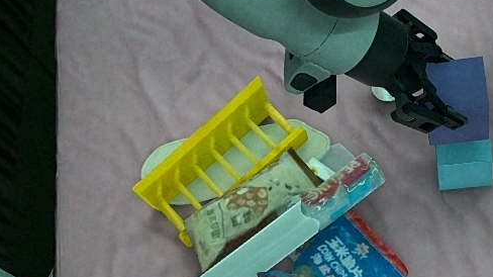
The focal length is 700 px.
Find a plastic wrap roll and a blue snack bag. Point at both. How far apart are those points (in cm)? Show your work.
Plastic wrap roll: at (349, 177), depth ≈ 88.6 cm
Blue snack bag: at (336, 269), depth ≈ 87.4 cm
Gap in the image plane ≈ 11.6 cm
Depth gap = 88.6 - 87.4 = 1.2 cm
Straight-line distance = sqrt(gap in the image plane^2 + depth gap^2) = sqrt(11.6^2 + 1.2^2) = 11.7 cm
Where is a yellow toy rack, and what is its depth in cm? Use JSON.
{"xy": [175, 167], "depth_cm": 91.8}
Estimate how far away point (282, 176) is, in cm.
92.5
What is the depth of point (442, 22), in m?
1.044
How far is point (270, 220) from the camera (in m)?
0.917
